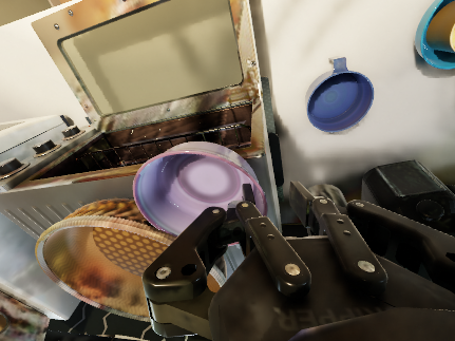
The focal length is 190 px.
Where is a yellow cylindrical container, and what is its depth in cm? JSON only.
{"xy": [451, 30], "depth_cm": 26.0}
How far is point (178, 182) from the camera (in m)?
0.20
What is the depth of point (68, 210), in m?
0.27
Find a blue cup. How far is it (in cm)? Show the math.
Position in the image: (355, 93)
Opposite edges: (313, 80), (364, 115)
Apparent size = sqrt((364 - 313)^2 + (115 - 80)^2) = 62 px
Physical size: about 11.2 cm
Distance = focal length * physical size / apparent size = 190 * 11.2 / 62 = 34.3 cm
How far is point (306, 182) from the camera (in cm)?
51.0
